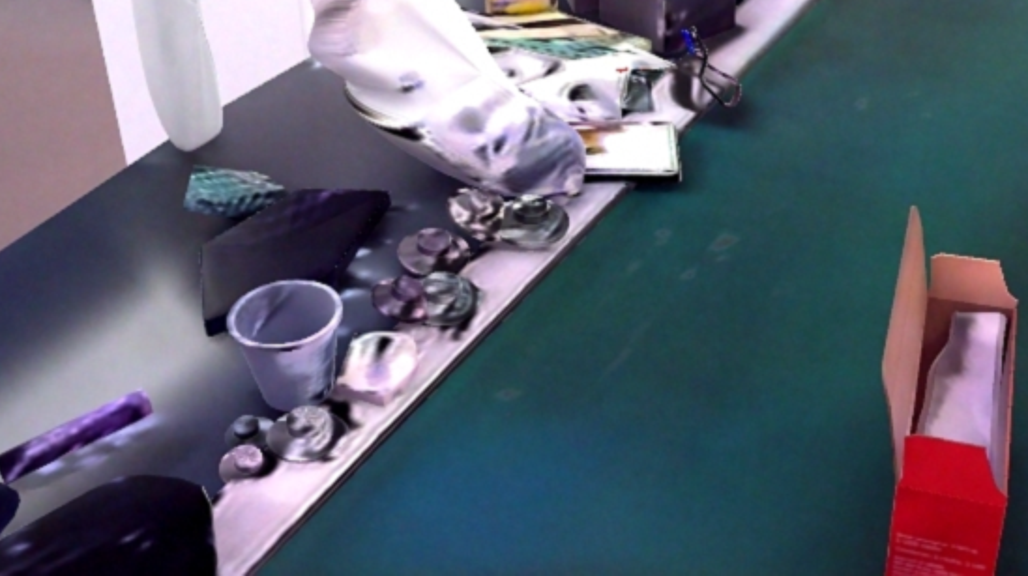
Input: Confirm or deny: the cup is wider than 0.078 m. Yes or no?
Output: no
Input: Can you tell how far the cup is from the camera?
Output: 0.775 m.
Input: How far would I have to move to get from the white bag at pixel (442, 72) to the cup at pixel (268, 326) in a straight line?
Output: The distance is about 0.261 m.
